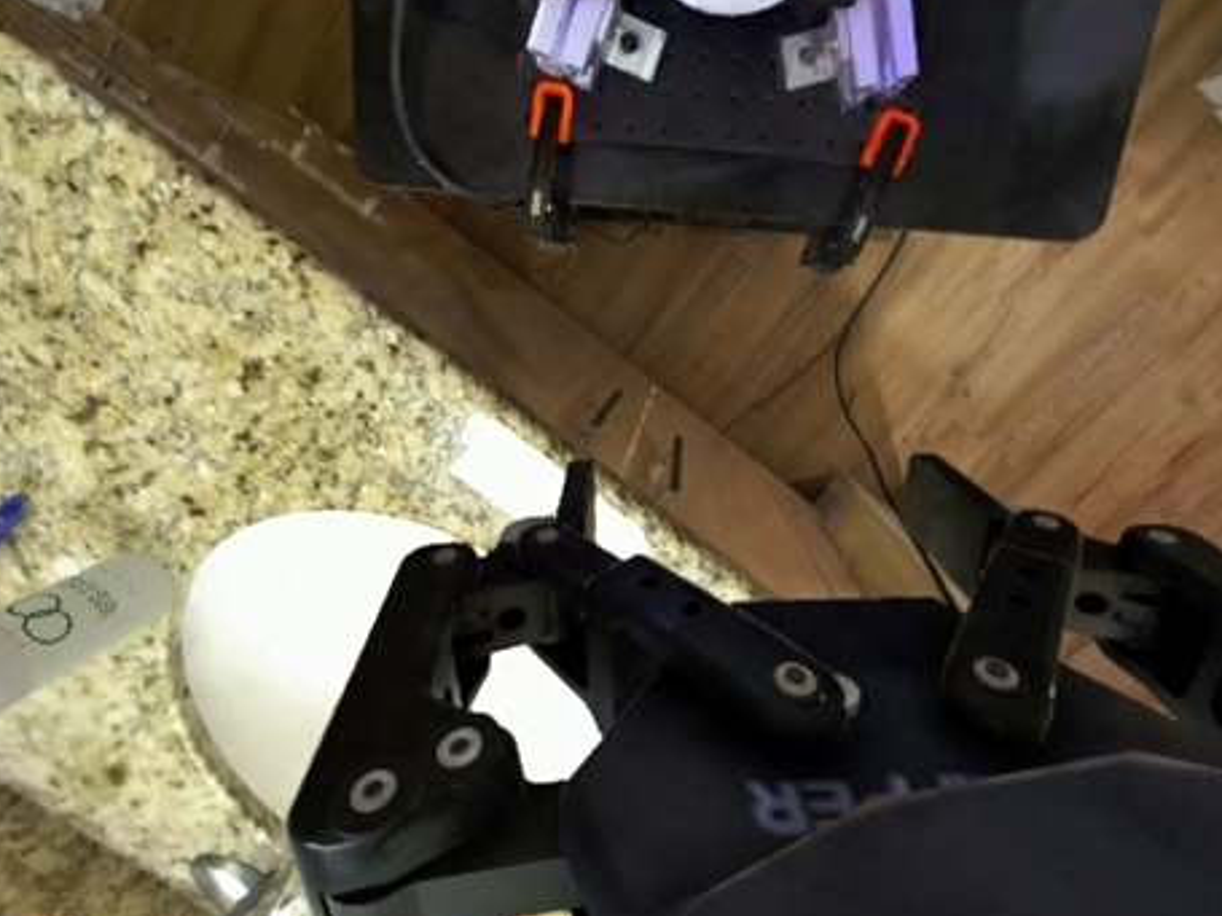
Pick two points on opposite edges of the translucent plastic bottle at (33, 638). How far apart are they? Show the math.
Physical size: about 5.4 cm
Edge pixels: (15, 602), (53, 679)
Apparent size = sqrt((53 - 15)^2 + (679 - 602)^2) = 86 px
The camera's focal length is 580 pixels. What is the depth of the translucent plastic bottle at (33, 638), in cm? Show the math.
Distance from the camera = focal length * physical size / apparent size = 580 * 5.4 / 86 = 36.4 cm
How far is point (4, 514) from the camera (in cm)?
43.0
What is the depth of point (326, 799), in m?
0.062
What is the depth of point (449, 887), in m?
0.063
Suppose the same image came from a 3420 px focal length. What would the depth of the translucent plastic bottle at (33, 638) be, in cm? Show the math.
Distance from the camera = focal length * physical size / apparent size = 3420 * 5.4 / 86 = 214.7 cm
